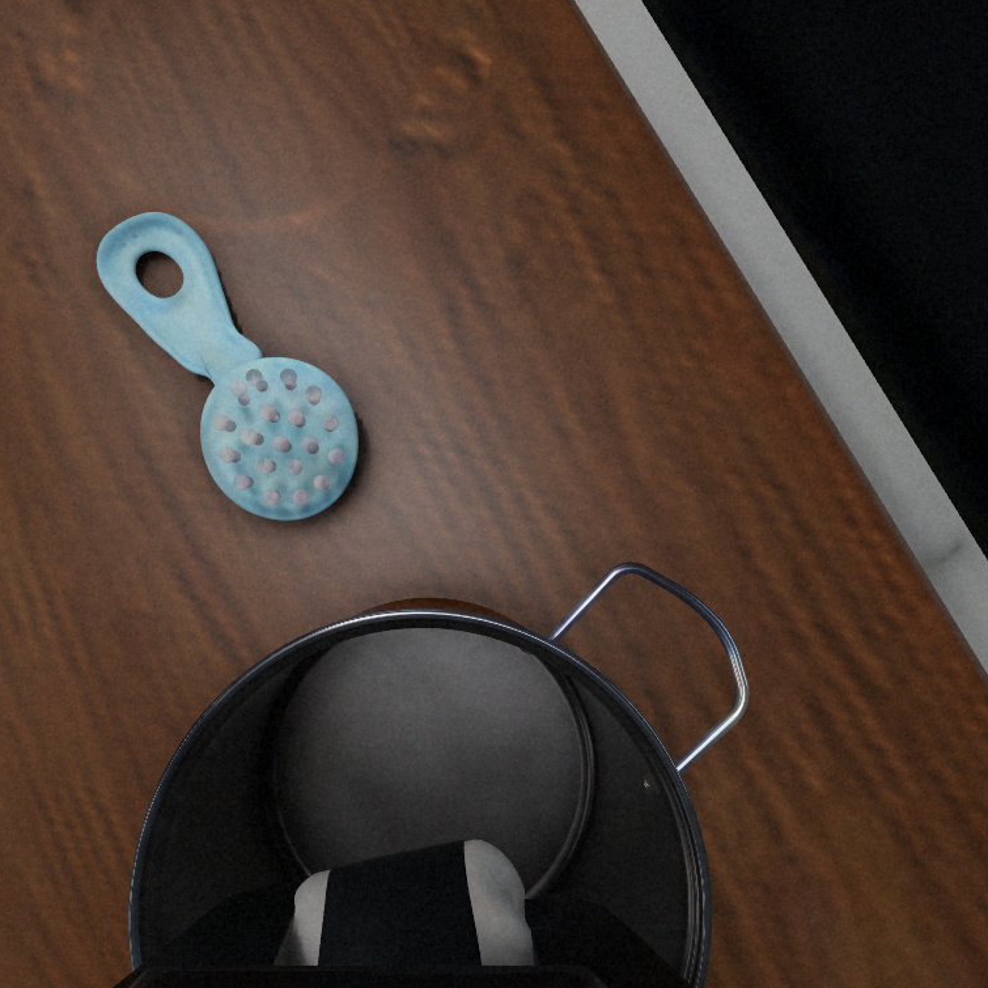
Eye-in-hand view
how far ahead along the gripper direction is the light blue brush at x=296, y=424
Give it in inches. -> 2.1in
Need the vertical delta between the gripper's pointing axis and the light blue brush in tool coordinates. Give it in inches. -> Up 3.6in
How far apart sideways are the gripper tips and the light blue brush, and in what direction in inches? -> Left 1.3in
